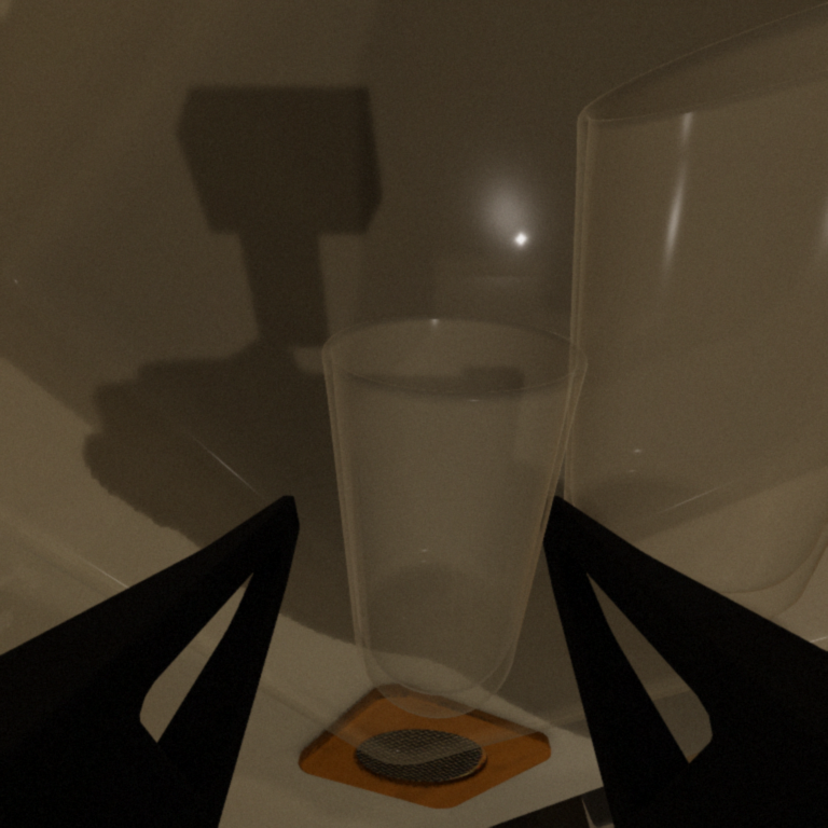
(1) How far above or below the gripper's pointing line is pixel x=470, y=771 in the wrist camera image, in centimeters? A rough figure will do.
Solution: Down: 30 cm
(2) nearest to the jaws — pixel x=539, y=735 or pixel x=370, y=775?
Solution: Pixel x=539, y=735
(3) Is pixel x=470, y=771 still farther away than 6.4 cm along the line the tool tip is pointing? True or false?
Solution: False
(4) Measure the sideways offset of pixel x=470, y=771 from the jaws. (in centimeters) A rough figure will do.
Solution: Right: 4 cm
